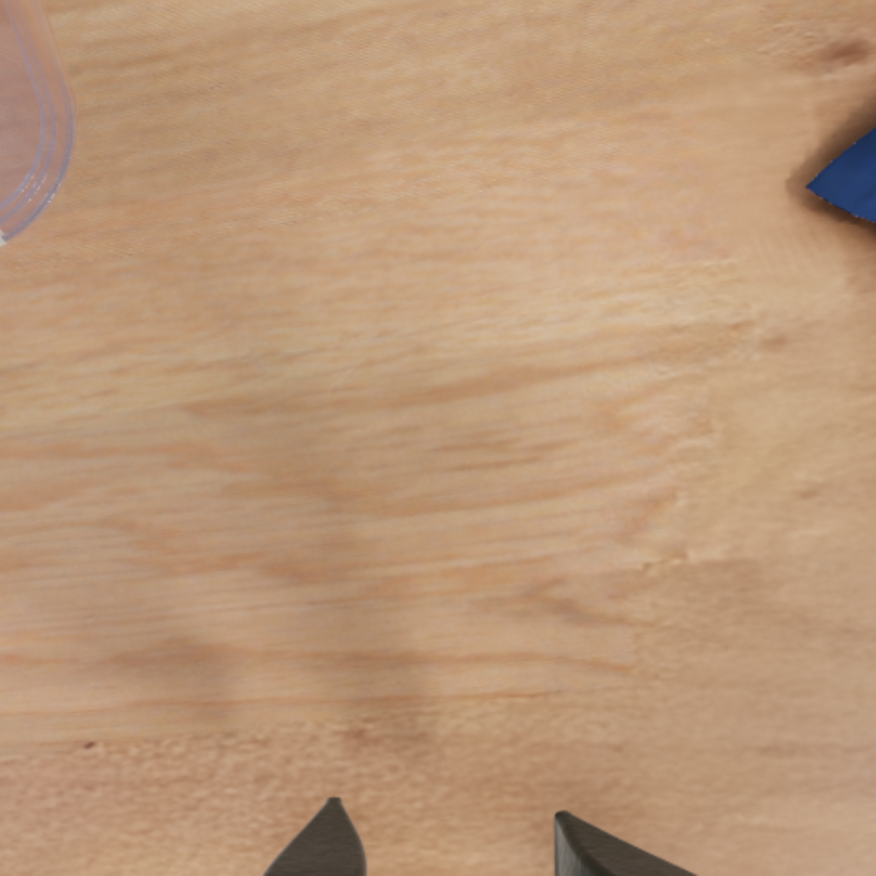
Looking down the gripper's axis, the fingertips are behind the spot at pixel (809, 738) by two centimetres.
To grasp the spot at pixel (583, 291), the jaws have to slide right.
Taken left-right from the claw, the spot at pixel (809, 738) is located eight centimetres to the right.
Projected onto the approach axis, the distance from the fingertips to the spot at pixel (583, 291) comes to three centimetres.
